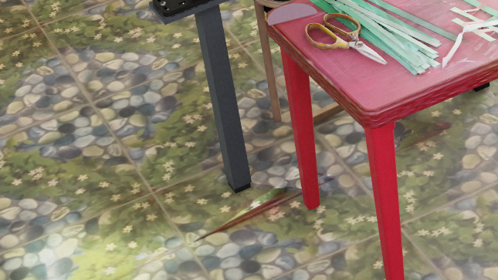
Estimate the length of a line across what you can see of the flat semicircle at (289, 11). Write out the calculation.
Physical size ≈ 9.0 cm
Opposite edges: (268, 17), (311, 6)
Size in pixels = sqrt((311 - 268)^2 + (17 - 6)^2) = 44 px
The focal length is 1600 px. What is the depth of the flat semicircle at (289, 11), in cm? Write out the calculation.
Distance from the camera = focal length * physical size / size in pixels = 1600 * 9.0 / 44 = 327.3 cm
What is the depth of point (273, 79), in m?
3.626
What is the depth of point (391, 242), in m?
3.074
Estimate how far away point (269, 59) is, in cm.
359.2
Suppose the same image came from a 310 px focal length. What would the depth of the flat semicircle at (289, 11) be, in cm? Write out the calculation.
Distance from the camera = focal length * physical size / size in pixels = 310 * 9.0 / 44 = 63.4 cm
